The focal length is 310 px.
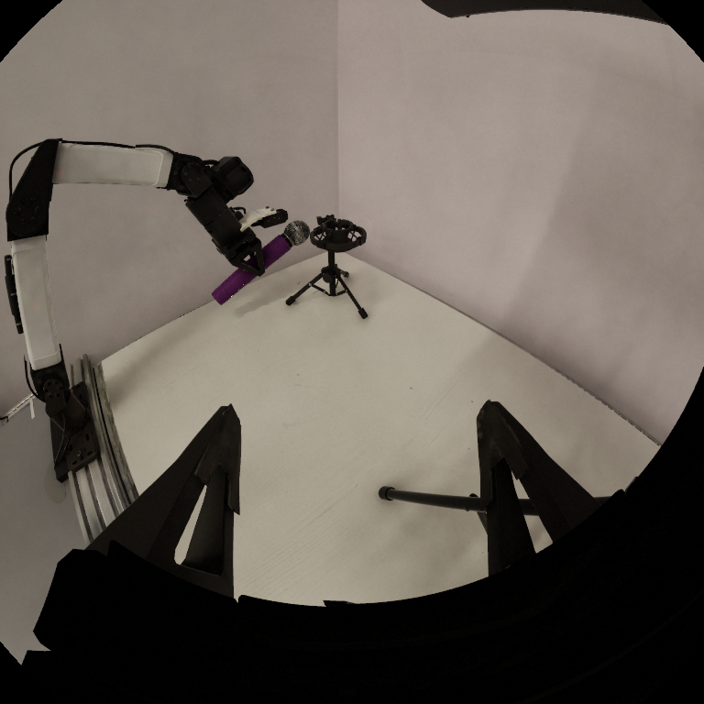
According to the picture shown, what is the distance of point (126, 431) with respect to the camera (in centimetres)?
43.0

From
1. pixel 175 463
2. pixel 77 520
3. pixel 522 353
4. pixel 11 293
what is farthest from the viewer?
pixel 522 353

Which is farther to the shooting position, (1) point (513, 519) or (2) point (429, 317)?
(2) point (429, 317)

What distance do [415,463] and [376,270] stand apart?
528 millimetres

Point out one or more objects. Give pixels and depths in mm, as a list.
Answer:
- black microphone tripod stand [335,236]: 487 mm
- purple glitter microphone [297,236]: 585 mm

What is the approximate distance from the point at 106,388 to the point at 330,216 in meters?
0.56

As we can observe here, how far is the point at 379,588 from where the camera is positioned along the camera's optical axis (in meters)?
0.29

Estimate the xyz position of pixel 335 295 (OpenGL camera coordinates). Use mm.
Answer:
(-37, 124, -681)

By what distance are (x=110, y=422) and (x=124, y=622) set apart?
2.140ft

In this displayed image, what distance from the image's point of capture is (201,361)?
1.815ft

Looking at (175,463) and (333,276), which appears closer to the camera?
(175,463)

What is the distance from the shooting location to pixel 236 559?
0.31 meters

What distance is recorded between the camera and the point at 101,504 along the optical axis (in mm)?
318

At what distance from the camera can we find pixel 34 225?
220 millimetres

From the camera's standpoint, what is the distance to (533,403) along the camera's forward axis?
48.2cm

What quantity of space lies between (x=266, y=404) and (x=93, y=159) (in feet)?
1.49

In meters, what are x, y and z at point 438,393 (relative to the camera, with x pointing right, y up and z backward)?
(0.143, -0.069, -0.503)

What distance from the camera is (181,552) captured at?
0.30m
